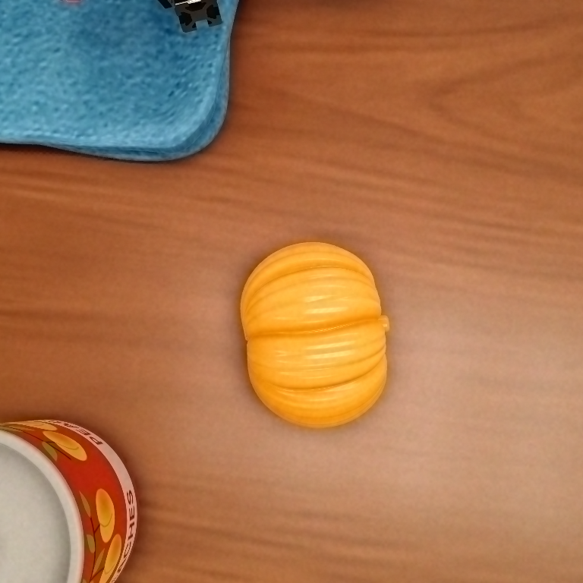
How do the spot at pixel (516, 53) and the orange pumpkin at (329, 336) compare, which is closer to the camera? -> The nearer one is the orange pumpkin at (329, 336).
Can you tell how far the spot at pixel (10, 8) is from the camera (m)? -> The spot at pixel (10, 8) sits about 0.228 meters away.
Please report the distance between the lens and the spot at pixel (578, 424). (Unit: m) -> Roughly 0.209 meters from the viewpoint.
